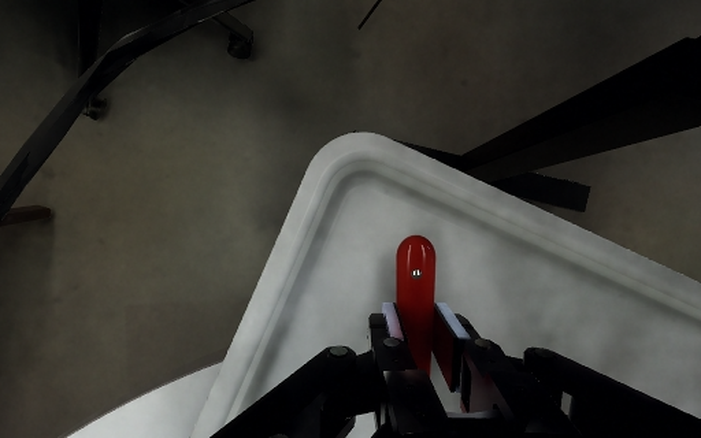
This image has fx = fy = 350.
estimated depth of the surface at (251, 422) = 8.2 centimeters
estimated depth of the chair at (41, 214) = 87.0 centimeters
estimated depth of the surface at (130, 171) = 90.9 centimeters
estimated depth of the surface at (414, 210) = 19.4 centimeters
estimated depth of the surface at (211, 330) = 91.4 centimeters
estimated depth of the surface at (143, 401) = 19.6 centimeters
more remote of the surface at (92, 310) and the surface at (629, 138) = the surface at (92, 310)
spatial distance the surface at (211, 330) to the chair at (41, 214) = 51.4 centimeters
